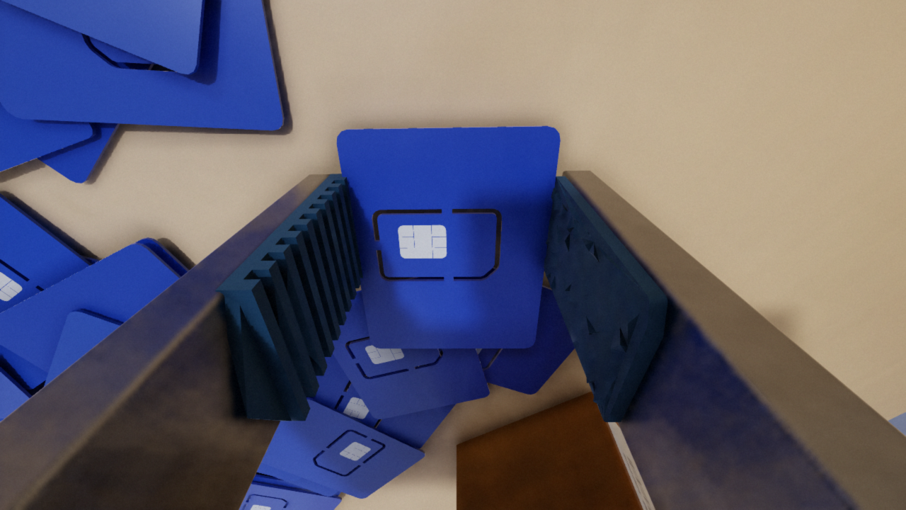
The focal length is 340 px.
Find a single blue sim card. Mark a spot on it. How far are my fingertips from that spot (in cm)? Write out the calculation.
Where the fingertips would meet: pixel (450, 223), depth ≈ 7.7 cm
Single blue sim card: pixel (435, 313), depth ≈ 8.5 cm
Forward = object depth - fingertip depth = 8.5 - 7.7 = 0.8 cm
Right of the fingertips ≈ -0.4 cm
Down from the fingertips ≈ 2.2 cm
Total distance = √(forward² + right² + down²) = √(0.8² + (-0.4)² + 2.2²) = 2.4 cm
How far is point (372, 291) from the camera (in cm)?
8.2
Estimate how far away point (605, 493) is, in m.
0.10
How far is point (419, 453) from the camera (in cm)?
13.6
